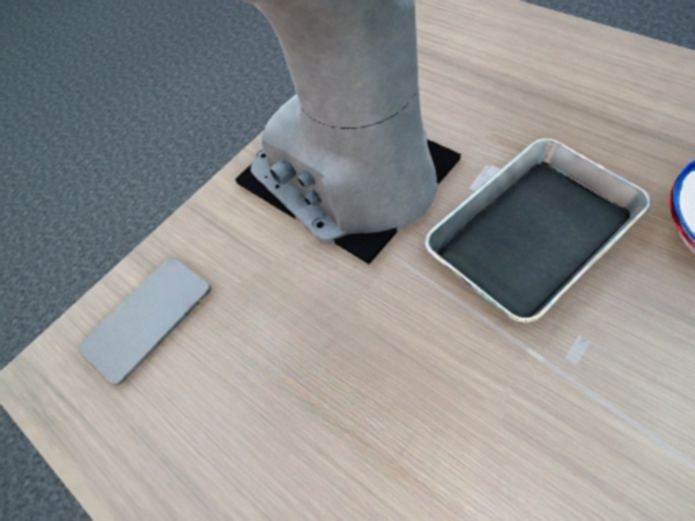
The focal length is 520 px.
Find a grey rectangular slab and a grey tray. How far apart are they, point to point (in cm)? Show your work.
Grey rectangular slab: pixel (185, 291), depth ≈ 54.3 cm
Grey tray: pixel (463, 216), depth ≈ 52.9 cm
Gap in the image plane ≈ 30.0 cm
Depth gap = 54.3 − 52.9 = 1.4 cm
Total distance = √(gap in the image plane² + depth gap²) = √(30.0² + 1.4²) = 30.0 cm
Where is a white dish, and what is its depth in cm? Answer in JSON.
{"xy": [687, 242], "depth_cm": 47.4}
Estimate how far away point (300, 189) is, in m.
0.576
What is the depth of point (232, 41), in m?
2.046
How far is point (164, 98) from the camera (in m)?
1.920
